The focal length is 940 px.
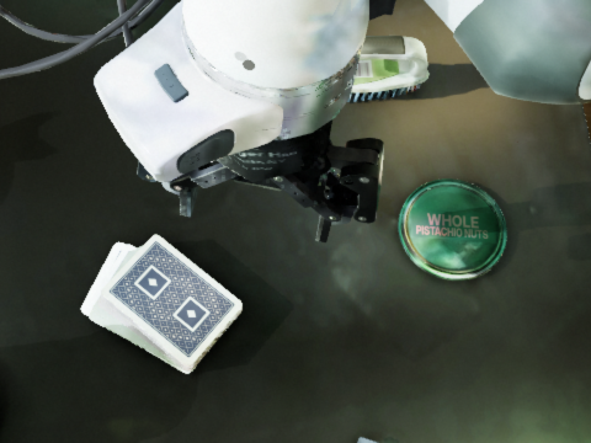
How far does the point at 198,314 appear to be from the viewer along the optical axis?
696mm

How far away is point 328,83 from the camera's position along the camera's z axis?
43.8cm

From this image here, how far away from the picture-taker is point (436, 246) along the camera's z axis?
0.753 meters

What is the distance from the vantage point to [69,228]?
73.5 cm

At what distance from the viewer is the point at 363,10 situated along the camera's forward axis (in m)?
0.430

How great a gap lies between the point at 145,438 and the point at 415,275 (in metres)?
0.243

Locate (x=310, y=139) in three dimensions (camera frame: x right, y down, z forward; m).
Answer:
(0.008, -0.044, 0.501)

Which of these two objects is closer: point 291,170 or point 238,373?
point 291,170

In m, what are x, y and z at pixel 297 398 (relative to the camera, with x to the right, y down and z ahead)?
(0.001, 0.131, 0.698)

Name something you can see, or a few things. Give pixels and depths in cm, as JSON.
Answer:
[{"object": "green round lid", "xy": [451, 220], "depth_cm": 76.3}, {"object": "white scrub brush", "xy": [377, 58], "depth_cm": 75.6}]

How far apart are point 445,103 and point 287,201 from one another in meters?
0.167

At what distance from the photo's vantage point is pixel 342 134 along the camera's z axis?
792 mm

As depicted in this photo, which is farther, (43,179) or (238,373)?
(43,179)

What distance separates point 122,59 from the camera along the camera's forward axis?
45.3 cm

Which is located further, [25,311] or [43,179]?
[43,179]

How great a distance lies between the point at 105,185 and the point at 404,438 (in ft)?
1.003

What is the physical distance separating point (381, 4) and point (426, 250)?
0.910 feet

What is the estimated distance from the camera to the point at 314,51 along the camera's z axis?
16.30 inches
